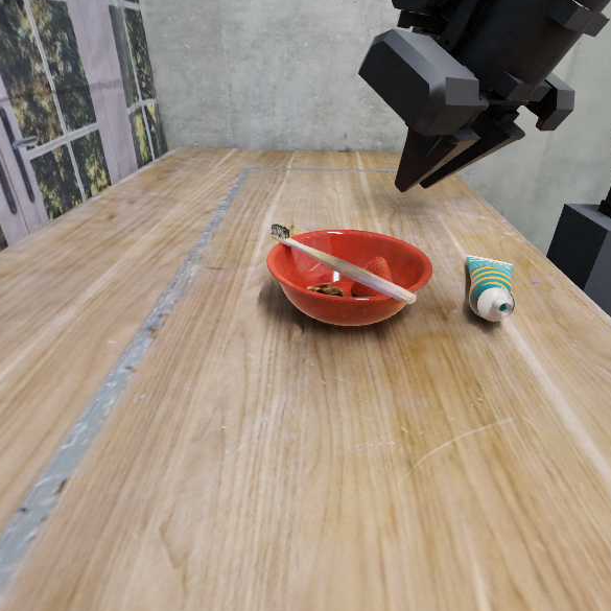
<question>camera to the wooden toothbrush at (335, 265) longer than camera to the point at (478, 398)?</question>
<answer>Yep</answer>
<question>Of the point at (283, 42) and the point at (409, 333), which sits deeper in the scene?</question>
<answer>The point at (283, 42)</answer>
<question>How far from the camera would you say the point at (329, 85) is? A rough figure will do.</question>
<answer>1.09 meters</answer>
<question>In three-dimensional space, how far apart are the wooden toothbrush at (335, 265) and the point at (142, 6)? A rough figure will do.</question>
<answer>1.05 meters</answer>
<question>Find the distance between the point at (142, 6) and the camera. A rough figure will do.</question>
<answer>1.03 meters</answer>
